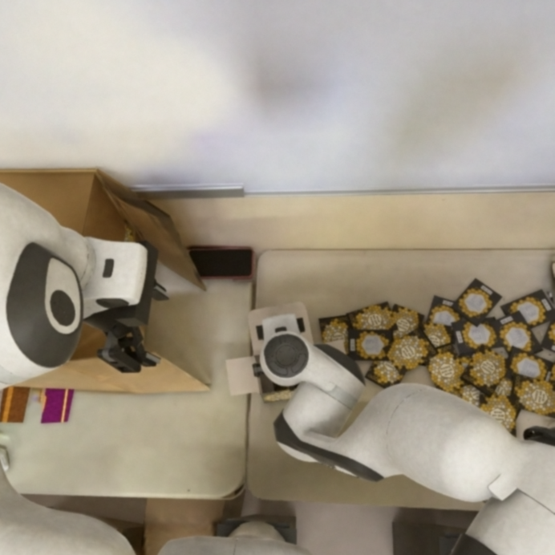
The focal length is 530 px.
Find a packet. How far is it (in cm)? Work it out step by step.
Pixel: (449, 373)
Endpoints: (430, 375), (461, 362)
Size in the image = sqrt((461 - 430)^2 + (375 - 362)^2) = 34 px
Actual size: about 7.5 cm
Distance from the camera = focal length * actual size / size in the image = 530 * 7.5 / 34 = 116.9 cm
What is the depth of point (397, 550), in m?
1.681
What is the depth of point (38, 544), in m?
0.414
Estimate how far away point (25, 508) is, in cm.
46.7
